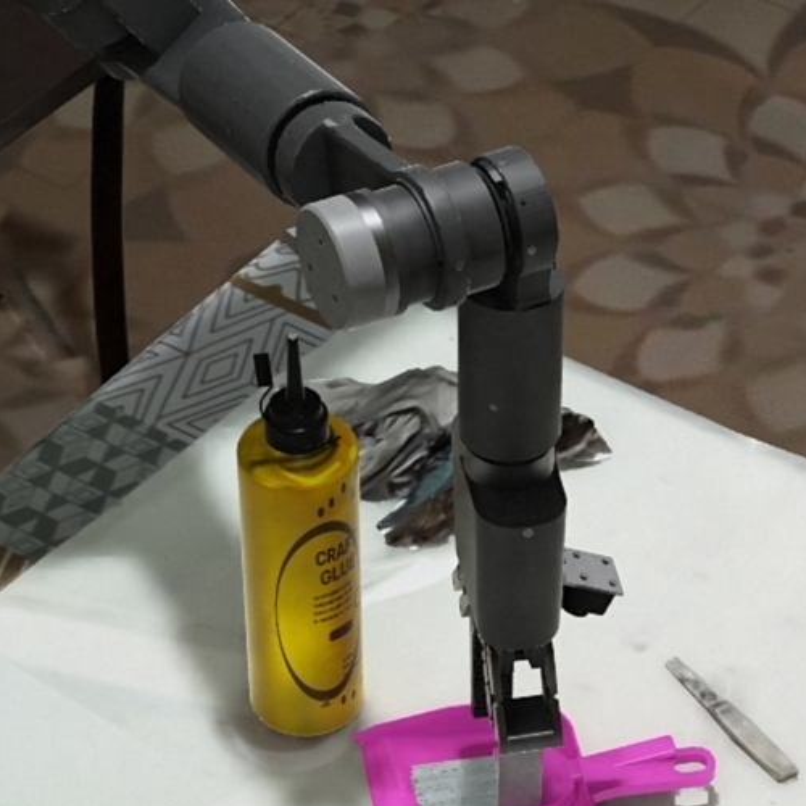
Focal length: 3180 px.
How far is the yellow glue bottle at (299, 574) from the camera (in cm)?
163.1
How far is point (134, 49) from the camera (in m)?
1.585
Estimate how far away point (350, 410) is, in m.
1.843
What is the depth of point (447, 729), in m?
1.683
